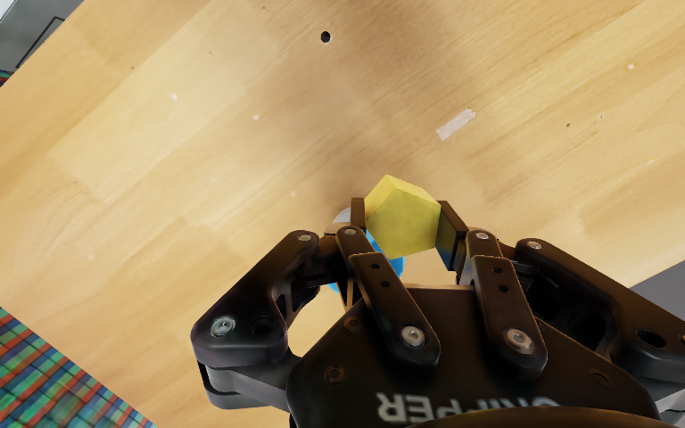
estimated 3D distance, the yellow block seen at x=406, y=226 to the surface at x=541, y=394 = 9.4 cm.
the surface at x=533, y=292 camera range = 12.3 cm.
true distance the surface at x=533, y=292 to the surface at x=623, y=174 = 31.5 cm.
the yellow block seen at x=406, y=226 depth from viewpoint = 15.0 cm.
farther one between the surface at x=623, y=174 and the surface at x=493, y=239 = The surface at x=623, y=174.
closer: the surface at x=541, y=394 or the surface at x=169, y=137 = The surface at x=541, y=394.
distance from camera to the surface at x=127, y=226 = 33.7 cm.
